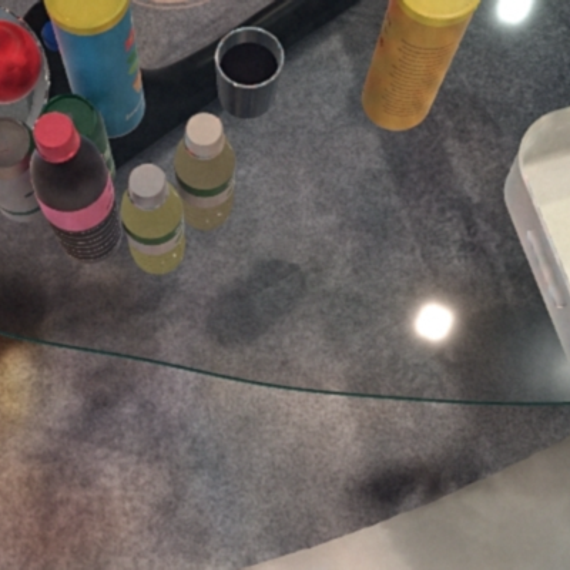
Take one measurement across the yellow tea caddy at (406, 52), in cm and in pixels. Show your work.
Real size ≈ 6.4 cm
Edge pixels: (377, 39), (445, 71)
Size in the image = √((445 − 377)² + (71 − 39)²) = 75 px
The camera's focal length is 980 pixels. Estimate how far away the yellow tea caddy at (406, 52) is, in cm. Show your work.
Distance from the camera = focal length × real size / size in the image = 980 × 6.4 / 75 = 83.6 cm
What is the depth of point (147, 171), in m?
0.75
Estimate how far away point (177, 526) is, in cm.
121.4
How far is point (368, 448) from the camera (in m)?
1.23
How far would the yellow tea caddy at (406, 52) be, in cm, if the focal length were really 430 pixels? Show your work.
Distance from the camera = focal length × real size / size in the image = 430 × 6.4 / 75 = 36.7 cm
